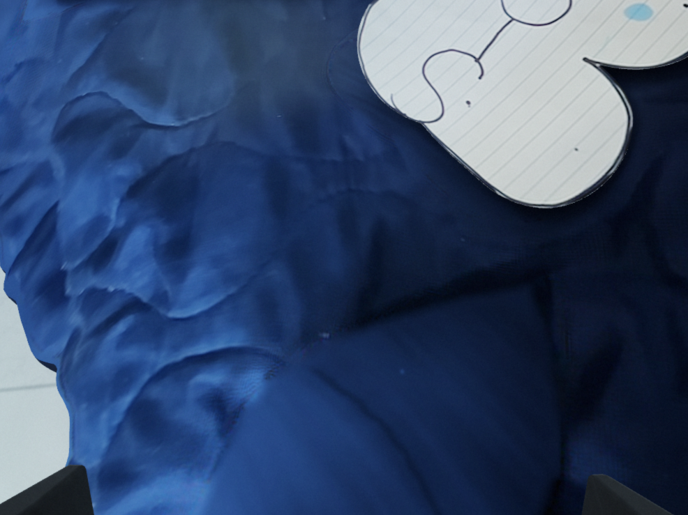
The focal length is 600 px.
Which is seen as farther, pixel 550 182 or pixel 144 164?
pixel 144 164

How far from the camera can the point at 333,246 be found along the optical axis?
232mm

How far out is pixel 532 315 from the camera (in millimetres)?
224

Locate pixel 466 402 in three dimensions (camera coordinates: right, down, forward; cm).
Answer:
(4.2, 5.0, 21.2)

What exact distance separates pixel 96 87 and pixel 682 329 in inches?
11.17

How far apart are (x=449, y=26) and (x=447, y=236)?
100mm

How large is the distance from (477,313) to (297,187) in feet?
0.280

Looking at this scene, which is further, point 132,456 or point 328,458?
point 132,456

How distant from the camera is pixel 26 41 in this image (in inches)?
12.96

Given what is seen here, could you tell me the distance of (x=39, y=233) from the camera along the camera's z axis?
1.076 feet

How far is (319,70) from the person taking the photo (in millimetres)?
293

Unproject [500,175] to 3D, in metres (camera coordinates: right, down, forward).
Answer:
(0.062, -0.032, 0.240)

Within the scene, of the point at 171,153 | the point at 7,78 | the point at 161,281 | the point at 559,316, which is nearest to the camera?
the point at 559,316

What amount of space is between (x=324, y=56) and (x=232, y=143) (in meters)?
0.070

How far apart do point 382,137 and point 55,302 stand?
0.198 m

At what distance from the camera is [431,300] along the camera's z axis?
0.748 ft

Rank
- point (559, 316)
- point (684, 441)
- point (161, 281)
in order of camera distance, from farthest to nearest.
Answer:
point (161, 281)
point (559, 316)
point (684, 441)

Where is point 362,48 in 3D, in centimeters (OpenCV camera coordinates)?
(0.8, -9.4, 26.5)

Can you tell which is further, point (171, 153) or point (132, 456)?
point (171, 153)

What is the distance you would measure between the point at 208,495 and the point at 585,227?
0.175 metres

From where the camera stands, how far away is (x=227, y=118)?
28.0 centimetres

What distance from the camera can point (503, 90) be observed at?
0.849ft

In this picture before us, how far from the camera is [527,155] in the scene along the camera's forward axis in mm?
246
